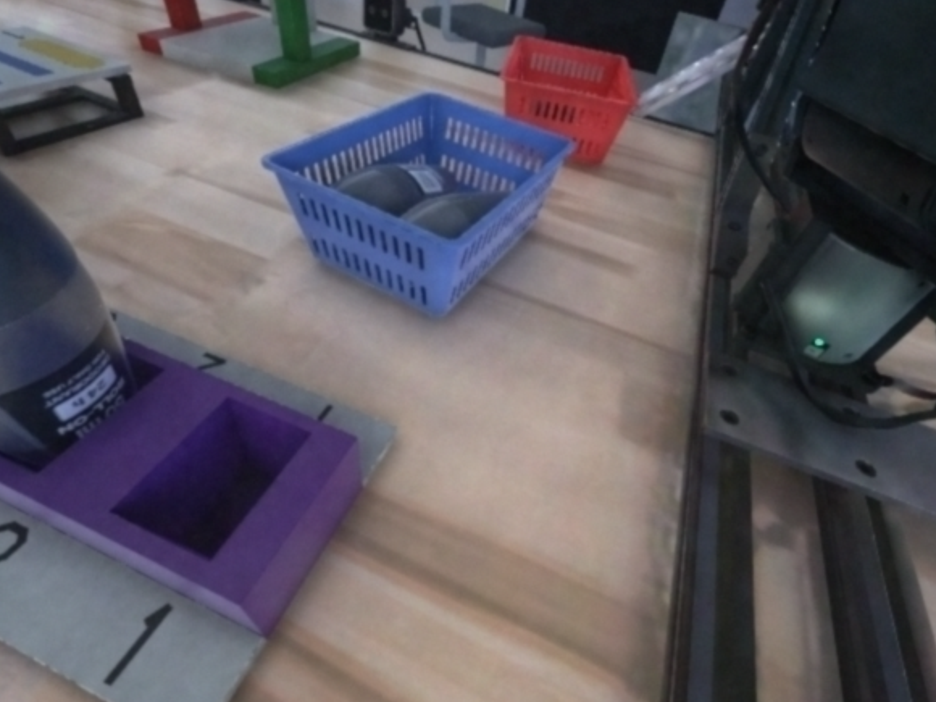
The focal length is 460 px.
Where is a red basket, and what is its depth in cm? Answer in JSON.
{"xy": [610, 94], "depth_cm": 46.9}
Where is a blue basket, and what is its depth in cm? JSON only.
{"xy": [451, 284], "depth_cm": 22.6}
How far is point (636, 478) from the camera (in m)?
0.20
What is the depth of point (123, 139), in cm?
33.2
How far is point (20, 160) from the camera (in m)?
0.30
